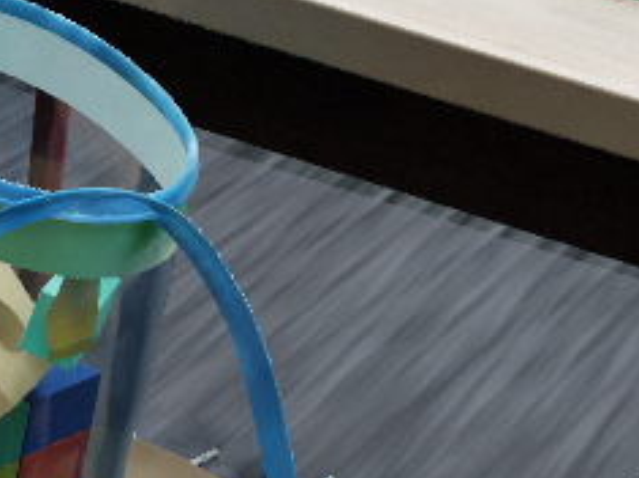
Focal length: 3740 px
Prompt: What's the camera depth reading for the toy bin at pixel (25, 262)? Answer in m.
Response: 2.04 m

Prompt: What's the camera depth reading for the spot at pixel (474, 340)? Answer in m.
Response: 4.58 m

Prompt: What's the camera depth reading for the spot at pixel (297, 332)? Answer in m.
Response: 4.49 m

